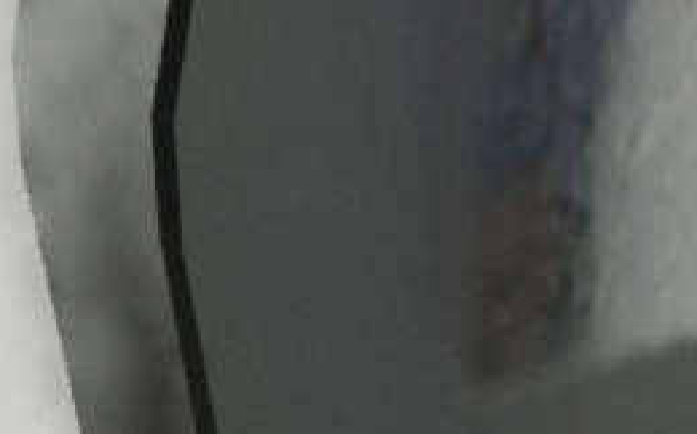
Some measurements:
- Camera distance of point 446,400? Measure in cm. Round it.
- 22 cm.
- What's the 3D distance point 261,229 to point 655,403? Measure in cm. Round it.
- It's about 6 cm.
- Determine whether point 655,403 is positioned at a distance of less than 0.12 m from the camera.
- Nope
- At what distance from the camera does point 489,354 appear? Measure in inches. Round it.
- Depth: 9 in.
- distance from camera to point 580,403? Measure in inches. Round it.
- Close to 9 in.
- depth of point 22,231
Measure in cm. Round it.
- The depth is 23 cm.
